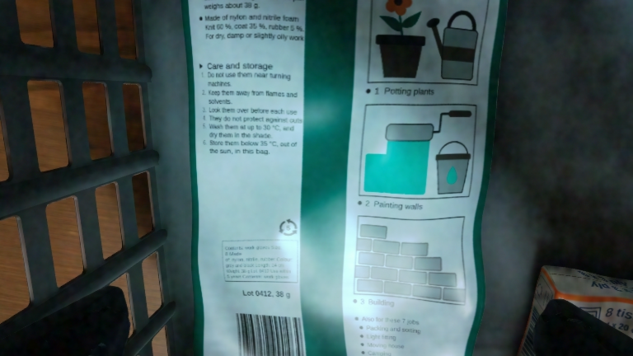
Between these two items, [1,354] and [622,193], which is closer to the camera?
[1,354]

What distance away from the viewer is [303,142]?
181 mm

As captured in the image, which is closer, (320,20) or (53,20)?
(53,20)

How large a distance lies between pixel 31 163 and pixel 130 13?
0.419 ft

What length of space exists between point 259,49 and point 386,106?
57 mm

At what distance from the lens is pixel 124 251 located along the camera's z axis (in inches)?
6.37

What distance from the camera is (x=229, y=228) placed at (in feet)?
0.625

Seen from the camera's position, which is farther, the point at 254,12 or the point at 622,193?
the point at 622,193

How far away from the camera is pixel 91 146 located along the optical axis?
231mm

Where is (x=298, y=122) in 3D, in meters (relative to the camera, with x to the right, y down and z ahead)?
(-0.008, -0.024, 0.179)

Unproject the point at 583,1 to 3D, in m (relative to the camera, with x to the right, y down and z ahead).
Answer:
(0.112, -0.074, 0.176)

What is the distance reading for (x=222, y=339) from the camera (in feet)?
0.674

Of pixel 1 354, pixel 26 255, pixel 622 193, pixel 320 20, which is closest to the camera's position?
pixel 1 354

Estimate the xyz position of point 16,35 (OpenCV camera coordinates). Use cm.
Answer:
(-8.0, -3.8, 11.2)

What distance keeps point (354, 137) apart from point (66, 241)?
7.12 inches

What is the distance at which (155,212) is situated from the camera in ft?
0.605

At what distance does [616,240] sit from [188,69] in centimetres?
21.0

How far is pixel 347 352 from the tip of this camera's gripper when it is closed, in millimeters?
118

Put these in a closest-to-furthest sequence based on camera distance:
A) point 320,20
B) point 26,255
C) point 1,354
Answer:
point 1,354, point 26,255, point 320,20

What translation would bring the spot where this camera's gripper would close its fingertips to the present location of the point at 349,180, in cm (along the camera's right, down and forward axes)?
(1.1, -3.2, 8.5)

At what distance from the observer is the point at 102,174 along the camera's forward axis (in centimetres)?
14.6

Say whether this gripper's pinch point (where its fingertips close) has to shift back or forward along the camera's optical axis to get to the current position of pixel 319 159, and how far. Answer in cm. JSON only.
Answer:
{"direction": "forward", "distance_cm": 8.5}

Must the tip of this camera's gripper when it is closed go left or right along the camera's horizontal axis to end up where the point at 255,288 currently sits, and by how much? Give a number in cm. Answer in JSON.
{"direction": "left", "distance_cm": 3.2}

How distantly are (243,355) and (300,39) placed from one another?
0.151 meters

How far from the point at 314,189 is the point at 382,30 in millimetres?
71

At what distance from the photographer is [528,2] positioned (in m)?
0.178

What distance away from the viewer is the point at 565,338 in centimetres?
8.3
